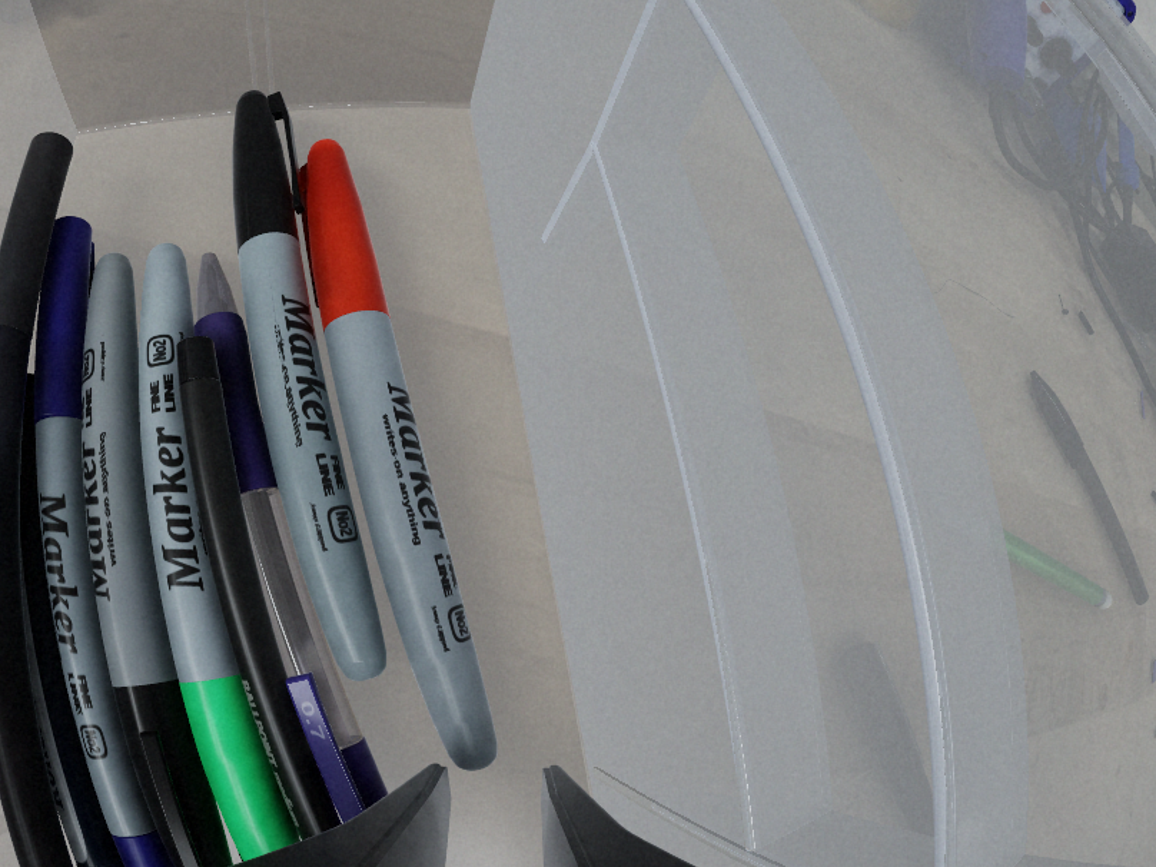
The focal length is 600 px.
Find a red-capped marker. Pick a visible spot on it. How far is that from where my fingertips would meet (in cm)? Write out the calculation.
Where the fingertips would meet: pixel (495, 781), depth ≈ 8.6 cm
Red-capped marker: pixel (422, 578), depth ≈ 9.6 cm
Ahead = object depth - fingertip depth = 9.6 - 8.6 = 1.0 cm
Right of the fingertips ≈ -1.2 cm
Down from the fingertips ≈ -3.5 cm
Straight-line distance = sqrt(ahead^2 + right^2 + down^2) = sqrt(1.0^2 + (-1.2)^2 + (-3.5)^2) = 3.8 cm
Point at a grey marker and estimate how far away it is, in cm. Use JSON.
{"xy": [344, 614], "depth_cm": 9.2}
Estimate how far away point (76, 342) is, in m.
0.097
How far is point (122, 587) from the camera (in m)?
0.082
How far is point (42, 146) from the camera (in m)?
0.096
